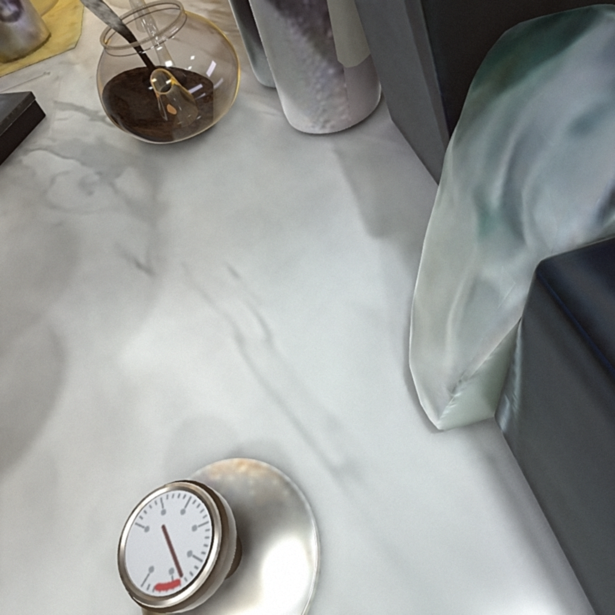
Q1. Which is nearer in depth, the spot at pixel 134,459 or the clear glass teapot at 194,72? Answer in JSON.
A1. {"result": "spot at pixel 134,459"}

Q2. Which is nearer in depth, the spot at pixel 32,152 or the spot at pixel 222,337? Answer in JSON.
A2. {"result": "spot at pixel 222,337"}

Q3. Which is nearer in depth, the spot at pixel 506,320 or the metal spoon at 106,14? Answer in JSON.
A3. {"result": "spot at pixel 506,320"}

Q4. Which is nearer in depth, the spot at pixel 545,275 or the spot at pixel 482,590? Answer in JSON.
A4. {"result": "spot at pixel 545,275"}

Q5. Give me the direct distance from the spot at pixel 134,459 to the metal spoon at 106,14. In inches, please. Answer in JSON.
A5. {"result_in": 10.2}

